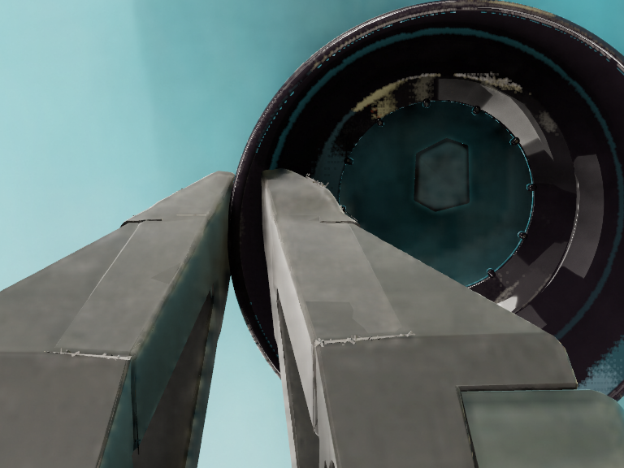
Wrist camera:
The distance from the camera to point column 428, row 382 is 9 cm.
The distance from the camera to point column 379, row 153 is 22 cm.
The distance from the camera to point column 244, row 433 is 23 cm.
The distance from the camera to point column 24, row 240 is 22 cm.
